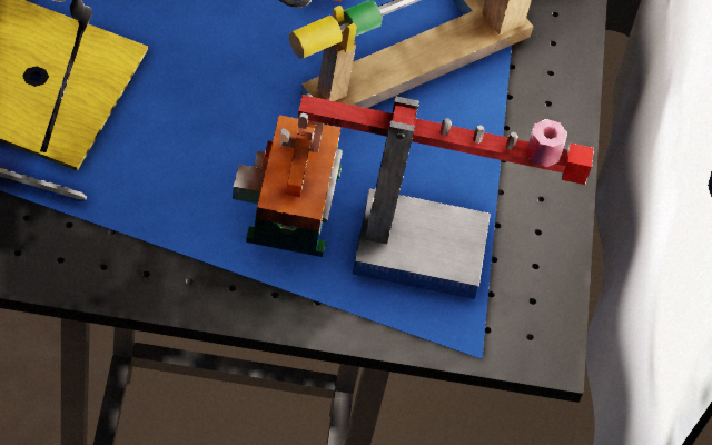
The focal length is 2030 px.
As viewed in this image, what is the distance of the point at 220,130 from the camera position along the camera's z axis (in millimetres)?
1485

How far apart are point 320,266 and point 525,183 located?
0.567ft

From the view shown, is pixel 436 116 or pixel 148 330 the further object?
pixel 436 116

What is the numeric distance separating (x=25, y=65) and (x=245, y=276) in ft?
0.781

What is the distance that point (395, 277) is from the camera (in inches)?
55.82

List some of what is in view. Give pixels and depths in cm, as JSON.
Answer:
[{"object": "poise", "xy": [546, 141], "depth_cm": 130.8}, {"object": "green-handled rod", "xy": [367, 11], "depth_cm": 143.5}, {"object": "orange block", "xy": [303, 178], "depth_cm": 136.1}, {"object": "yellow knob", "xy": [308, 43], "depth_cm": 141.5}, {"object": "steelyard", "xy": [405, 240], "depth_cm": 142.4}]

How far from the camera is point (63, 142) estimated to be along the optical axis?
1456 millimetres

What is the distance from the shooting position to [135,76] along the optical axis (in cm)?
150.4

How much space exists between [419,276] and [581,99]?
8.85 inches

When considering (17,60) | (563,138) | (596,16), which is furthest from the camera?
(596,16)

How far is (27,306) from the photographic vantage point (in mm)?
1387

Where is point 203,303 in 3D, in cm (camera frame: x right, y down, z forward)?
(-10.5, 5.6, 140.0)

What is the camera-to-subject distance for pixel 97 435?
2.107 m

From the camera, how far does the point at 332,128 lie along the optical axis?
1408 mm

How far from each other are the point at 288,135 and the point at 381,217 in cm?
9.0

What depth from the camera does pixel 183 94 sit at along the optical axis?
150.0cm

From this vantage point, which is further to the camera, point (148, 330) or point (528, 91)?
point (528, 91)

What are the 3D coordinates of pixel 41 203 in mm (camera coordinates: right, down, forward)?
(-221, -14, 1430)
